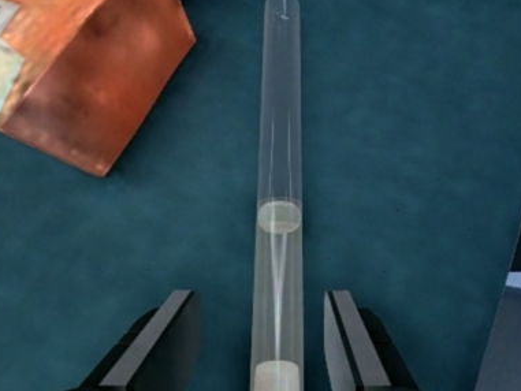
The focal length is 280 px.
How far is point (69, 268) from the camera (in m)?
0.12
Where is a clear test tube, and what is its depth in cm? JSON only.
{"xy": [271, 379], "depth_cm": 9.2}
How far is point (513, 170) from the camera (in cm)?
13.3
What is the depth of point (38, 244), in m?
0.12
